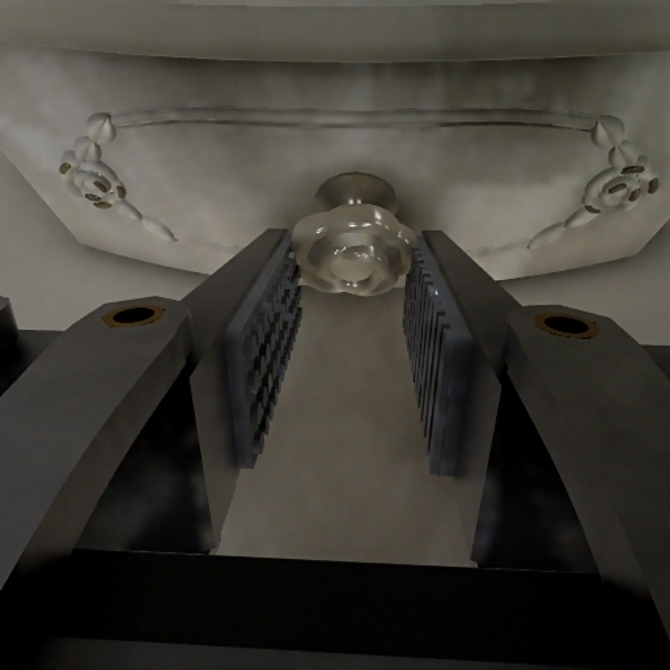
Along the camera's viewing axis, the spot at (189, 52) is 6.7 centimetres out.
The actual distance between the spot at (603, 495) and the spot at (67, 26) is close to 8.5 centimetres.
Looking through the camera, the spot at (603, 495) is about 2.6 centimetres away.
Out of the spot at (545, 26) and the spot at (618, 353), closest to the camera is the spot at (618, 353).
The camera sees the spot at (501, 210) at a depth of 10.9 centimetres.
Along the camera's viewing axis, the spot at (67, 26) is 6.6 centimetres out.
